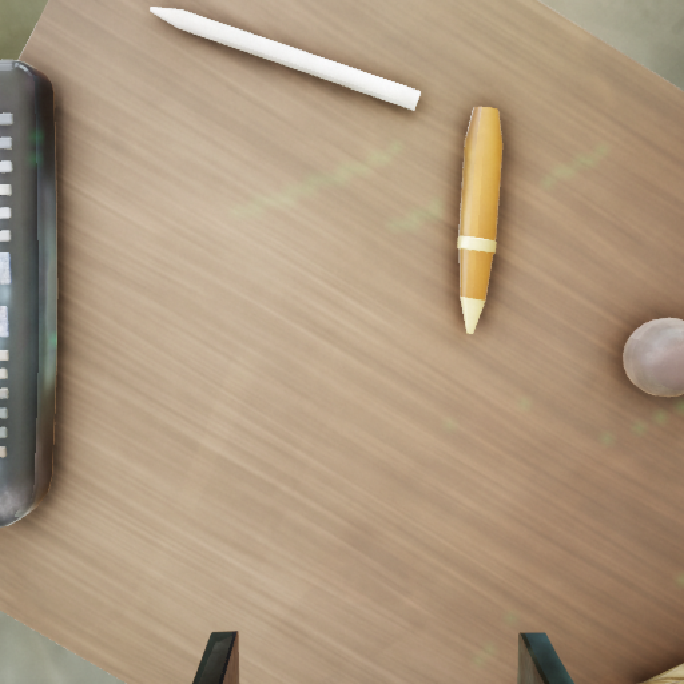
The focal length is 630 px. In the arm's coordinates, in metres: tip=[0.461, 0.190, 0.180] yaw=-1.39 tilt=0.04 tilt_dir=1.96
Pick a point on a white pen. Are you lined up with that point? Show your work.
White pen: pixel (234, 38)
Where the gripper would land: (371, 481)
Offset right in the image ≈ -0.063 m
Offset up in the image ≈ 0.208 m
Image right, in the arm's axes = (cos(yaw), sin(yaw)) = (cos(-1.39), sin(-1.39)) = (0.180, -0.984)
Image up, in the arm's axes = (-sin(yaw), cos(yaw)) = (0.984, 0.180)
Move = offset right × image right + offset up × image up = -0.063 × (0.180, -0.984) + 0.208 × (0.984, 0.180) = (0.193, 0.099) m
Goal = tip + move = (0.461, 0.190) + (0.193, 0.099) = (0.654, 0.289) m
Distance to move = √(0.193² + 0.099²) = 0.217 m
Lined up (within 0.02 m)? 0.217 ≥ 0.02, so no
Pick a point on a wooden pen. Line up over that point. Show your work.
Wooden pen: pixel (488, 175)
Where the gripper would land: (371, 481)
Offset right in the image ≈ 0.051 m
Offset up in the image ≈ 0.146 m
Image right, in the arm's axes = (cos(yaw), sin(yaw)) = (cos(-1.39), sin(-1.39)) = (0.180, -0.984)
Image up, in the arm's axes = (-sin(yaw), cos(yaw)) = (0.984, 0.180)
Move = offset right × image right + offset up × image up = 0.051 × (0.180, -0.984) + 0.146 × (0.984, 0.180) = (0.153, -0.024) m
Goal = tip + move = (0.461, 0.190) + (0.153, -0.024) = (0.614, 0.166) m
Distance to move = √(0.153² + (-0.024)²) = 0.155 m
Lined up before the move (within 0.02 m)? 0.155 ≥ 0.02, so no
